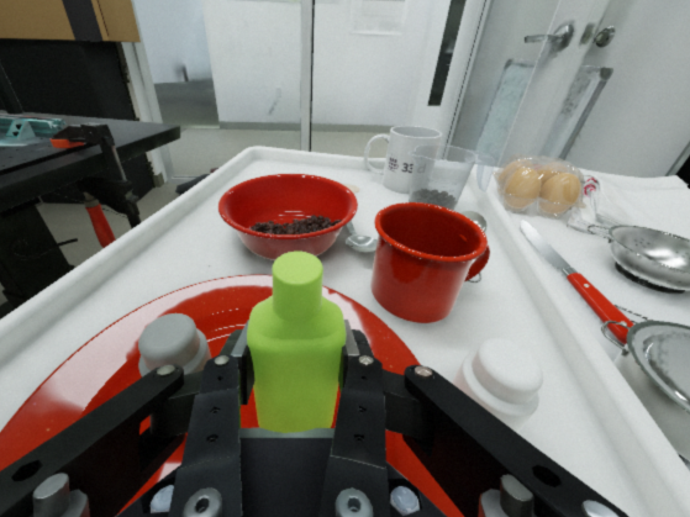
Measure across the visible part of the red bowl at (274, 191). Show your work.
Real size ≈ 14.1 cm
Opposite edges: (220, 217), (353, 217)
Size in pixels = 353 - 220 = 133 px
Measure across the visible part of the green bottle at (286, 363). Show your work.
Real size ≈ 3.7 cm
Opposite edges: (253, 363), (339, 363)
Size in pixels = 339 - 253 = 86 px
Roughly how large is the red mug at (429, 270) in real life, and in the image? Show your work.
Real size ≈ 11.0 cm
Opposite edges: (426, 322), (434, 205)
Size in pixels = √((434 - 426)² + (322 - 205)²) = 117 px
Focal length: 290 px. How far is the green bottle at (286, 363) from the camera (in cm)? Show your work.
Distance from the camera = focal length · real size / size in pixels = 290 · 3.7 / 86 = 12.5 cm
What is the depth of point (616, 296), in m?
0.30
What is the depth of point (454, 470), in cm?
8.0
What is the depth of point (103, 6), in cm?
139.0
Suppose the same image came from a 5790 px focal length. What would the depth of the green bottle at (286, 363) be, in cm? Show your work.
Distance from the camera = focal length · real size / size in pixels = 5790 · 3.7 / 86 = 249.1 cm
